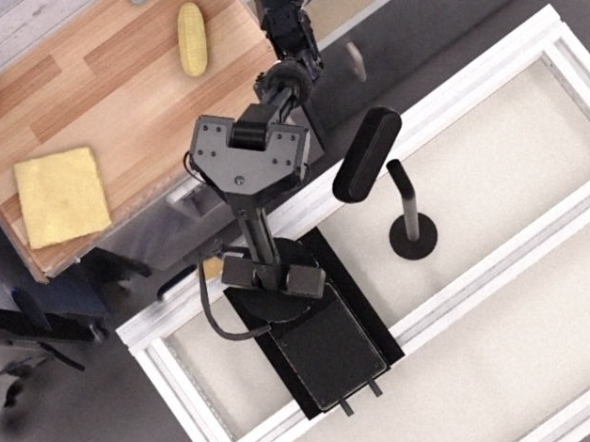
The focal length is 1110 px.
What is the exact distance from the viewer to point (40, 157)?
54.92 inches

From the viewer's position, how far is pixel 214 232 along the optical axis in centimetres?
186.3

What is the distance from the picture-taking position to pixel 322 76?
1.593 meters

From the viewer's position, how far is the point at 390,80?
186.2 cm

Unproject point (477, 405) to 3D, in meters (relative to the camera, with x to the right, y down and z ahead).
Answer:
(0.221, 0.224, 1.337)

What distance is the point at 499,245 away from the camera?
1359mm

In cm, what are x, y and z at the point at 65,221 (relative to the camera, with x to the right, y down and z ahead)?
(-28.7, 0.1, 138.2)

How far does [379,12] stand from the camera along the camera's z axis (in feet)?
4.927

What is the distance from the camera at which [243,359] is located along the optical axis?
137.9 centimetres

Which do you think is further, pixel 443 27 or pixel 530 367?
pixel 443 27

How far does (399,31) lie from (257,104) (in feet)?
2.136

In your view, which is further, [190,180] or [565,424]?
[190,180]

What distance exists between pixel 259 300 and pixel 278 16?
316 millimetres

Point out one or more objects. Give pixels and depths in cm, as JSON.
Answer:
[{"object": "yellow cloth", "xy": [47, 183], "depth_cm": 139.1}, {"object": "yellow corn cob", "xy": [191, 23], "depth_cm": 136.6}]

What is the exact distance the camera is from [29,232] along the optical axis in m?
1.386

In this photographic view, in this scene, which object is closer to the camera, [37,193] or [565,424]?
[565,424]

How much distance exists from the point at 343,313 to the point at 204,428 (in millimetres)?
235

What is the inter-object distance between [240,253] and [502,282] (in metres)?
0.311
